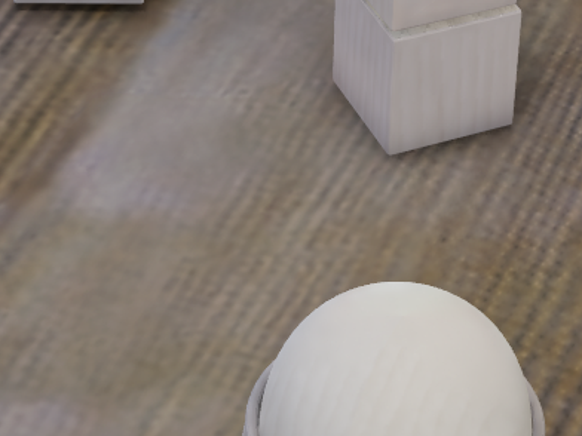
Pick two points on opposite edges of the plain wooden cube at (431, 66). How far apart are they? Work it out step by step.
Physical size ≈ 4.1 cm
Edge pixels: (334, 58), (516, 73)
Size in pixels = √((516 - 334)² + (73 - 58)²) = 183 px
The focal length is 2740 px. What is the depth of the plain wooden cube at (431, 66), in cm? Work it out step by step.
Distance = focal length · physical size / size in pixels = 2740 · 4.1 / 183 = 61.4 cm
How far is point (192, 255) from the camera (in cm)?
55.3
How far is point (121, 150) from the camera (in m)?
0.580
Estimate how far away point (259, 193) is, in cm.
57.0
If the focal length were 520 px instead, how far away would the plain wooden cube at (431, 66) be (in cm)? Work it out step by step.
Distance = focal length · physical size / size in pixels = 520 · 4.1 / 183 = 11.7 cm
